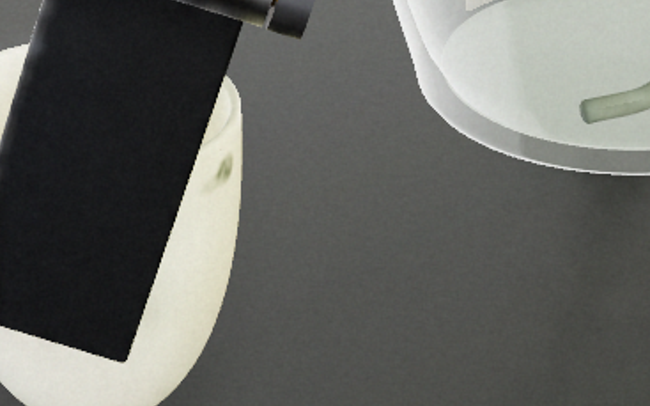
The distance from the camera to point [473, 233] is 553 mm.
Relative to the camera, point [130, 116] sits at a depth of 433 mm.
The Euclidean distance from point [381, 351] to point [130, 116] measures 101 mm.
